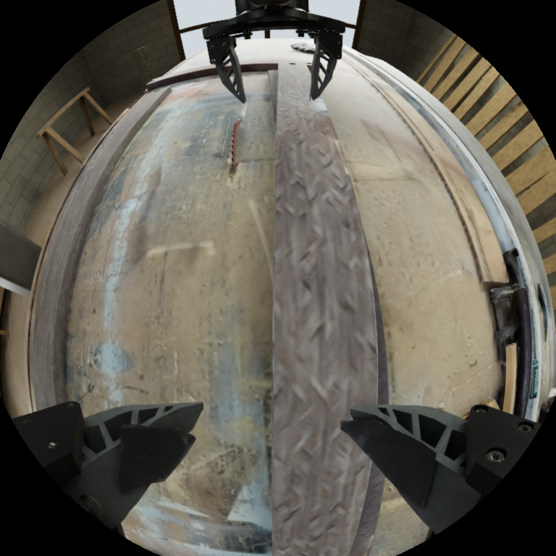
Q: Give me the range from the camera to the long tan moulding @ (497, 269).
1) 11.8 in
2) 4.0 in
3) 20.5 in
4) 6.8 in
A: 4) 6.8 in
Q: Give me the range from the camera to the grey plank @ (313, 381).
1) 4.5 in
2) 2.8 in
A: 1) 4.5 in
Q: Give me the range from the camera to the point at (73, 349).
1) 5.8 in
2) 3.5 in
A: 1) 5.8 in
